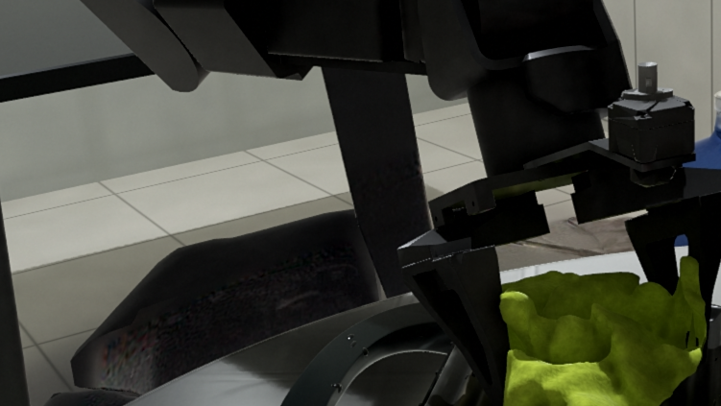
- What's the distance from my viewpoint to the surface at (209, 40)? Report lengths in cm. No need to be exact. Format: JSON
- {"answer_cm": 75}
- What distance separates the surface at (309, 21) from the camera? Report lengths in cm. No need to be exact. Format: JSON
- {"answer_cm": 68}
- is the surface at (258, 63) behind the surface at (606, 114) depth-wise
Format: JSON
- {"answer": true}
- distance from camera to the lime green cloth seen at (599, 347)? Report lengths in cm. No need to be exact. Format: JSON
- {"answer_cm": 54}
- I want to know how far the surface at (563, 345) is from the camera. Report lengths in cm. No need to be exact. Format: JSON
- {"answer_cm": 53}
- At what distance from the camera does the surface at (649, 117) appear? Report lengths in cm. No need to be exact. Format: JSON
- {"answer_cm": 47}
